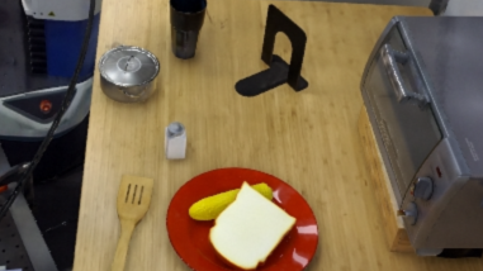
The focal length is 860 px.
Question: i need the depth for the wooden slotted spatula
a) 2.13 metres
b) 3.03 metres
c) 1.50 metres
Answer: c) 1.50 metres

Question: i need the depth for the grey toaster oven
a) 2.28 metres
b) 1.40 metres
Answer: b) 1.40 metres

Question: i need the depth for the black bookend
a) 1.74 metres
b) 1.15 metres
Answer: a) 1.74 metres

